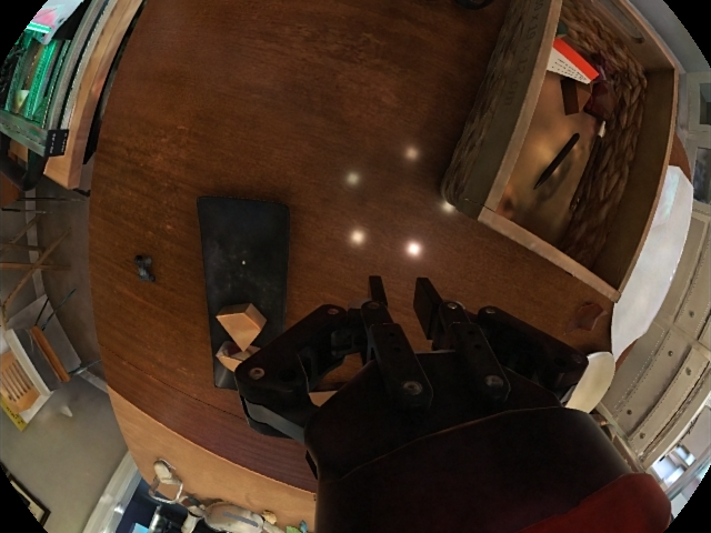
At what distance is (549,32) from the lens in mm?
117

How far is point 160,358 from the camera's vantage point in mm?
360

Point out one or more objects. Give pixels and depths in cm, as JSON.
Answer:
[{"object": "dark pen", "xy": [571, 143], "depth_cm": 23.5}, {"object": "card", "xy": [563, 57], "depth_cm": 19.2}]

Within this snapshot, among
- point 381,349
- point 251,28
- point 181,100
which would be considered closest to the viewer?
point 381,349

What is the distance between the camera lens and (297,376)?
0.079 metres

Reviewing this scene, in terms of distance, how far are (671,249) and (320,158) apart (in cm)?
62.5

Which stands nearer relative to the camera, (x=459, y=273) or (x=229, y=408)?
(x=459, y=273)

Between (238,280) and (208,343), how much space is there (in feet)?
0.405

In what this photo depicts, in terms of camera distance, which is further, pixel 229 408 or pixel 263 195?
pixel 229 408

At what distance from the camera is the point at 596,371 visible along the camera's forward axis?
363 millimetres

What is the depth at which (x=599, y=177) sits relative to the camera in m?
0.234

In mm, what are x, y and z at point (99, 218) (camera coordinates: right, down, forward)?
(-371, -70, 283)

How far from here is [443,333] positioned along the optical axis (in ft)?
0.414

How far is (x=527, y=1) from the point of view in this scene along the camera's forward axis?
0.147m

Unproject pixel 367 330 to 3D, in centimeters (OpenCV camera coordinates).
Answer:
(0.5, 2.5, 10.9)

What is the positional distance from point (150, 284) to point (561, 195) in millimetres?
543

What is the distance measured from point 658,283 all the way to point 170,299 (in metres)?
0.817

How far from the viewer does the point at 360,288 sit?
31.3 centimetres
